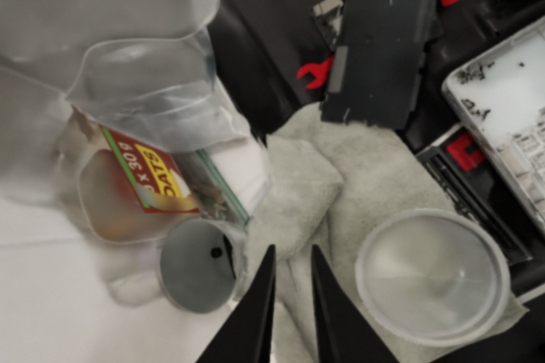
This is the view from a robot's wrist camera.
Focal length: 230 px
**If I wanted my jaws lined up with the dark grey panel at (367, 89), how far would I slide sideways (inches)? Round it.**
right: 4

**Relative to where the hand is now, is the clear plastic bag at (179, 99) left or right?**
left

**quick check: the black screwdriver bit case at (504, 234) left or right of the tool tip**
right

**Where's point (187, 253) relative to the claw, left or right?**
left

**Determine if the end effector, advanced 4in along its pointing direction, would still be short of the dark grey panel. Yes or no?**
yes

